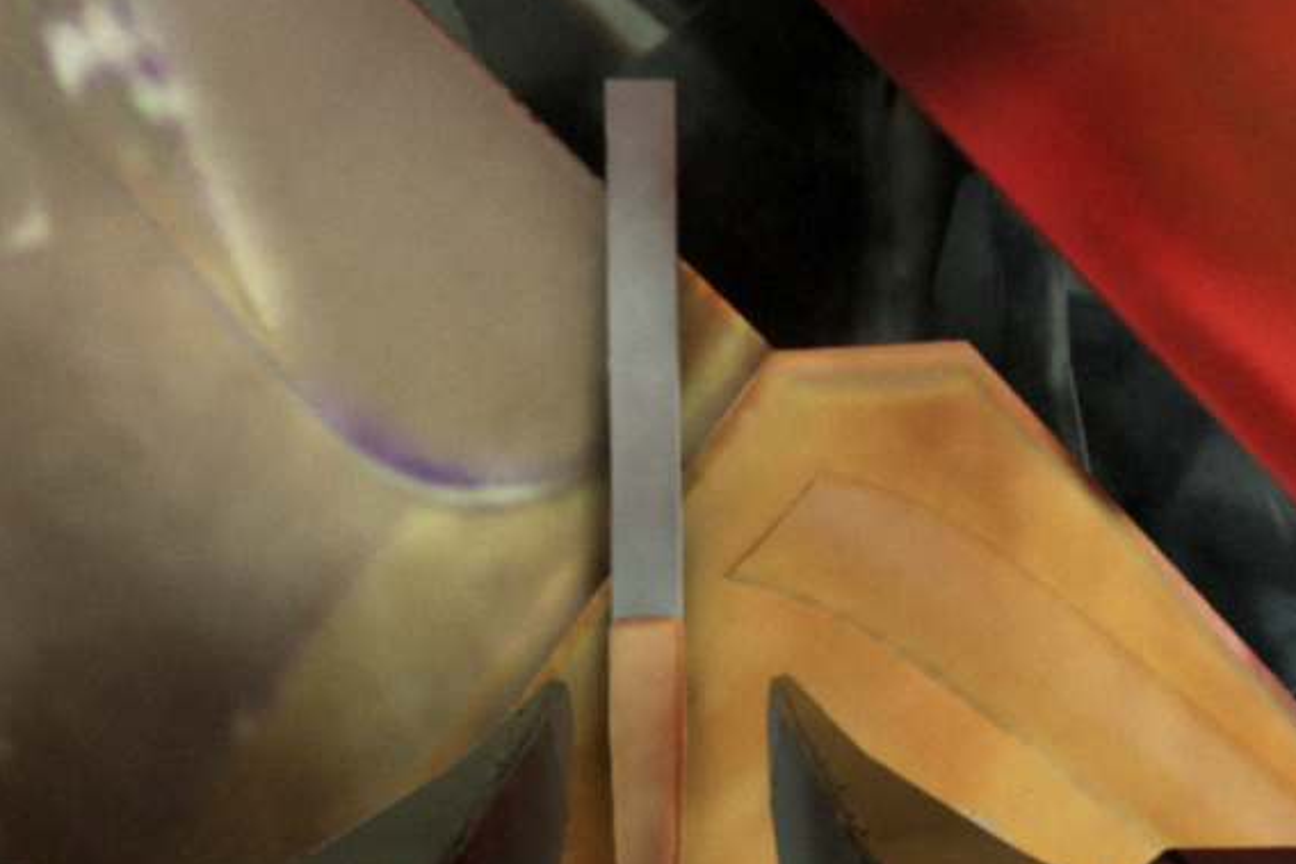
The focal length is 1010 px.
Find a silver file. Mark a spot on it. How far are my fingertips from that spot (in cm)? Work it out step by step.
Where the fingertips would meet: pixel (666, 668), depth ~ 14.0 cm
Silver file: pixel (655, 680), depth ~ 16.1 cm
Ahead = object depth - fingertip depth = 16.1 - 14.0 = 2.1 cm
Right of the fingertips ~ -0.3 cm
Down from the fingertips ~ 0.7 cm
Straight-line distance = sqrt(ahead**2 + right**2 + down**2) = sqrt(2.1**2 + (-0.3)**2 + 0.7**2) = 2.2 cm
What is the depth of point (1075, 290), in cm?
80.1
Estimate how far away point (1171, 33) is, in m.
0.11
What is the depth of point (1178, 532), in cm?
88.2
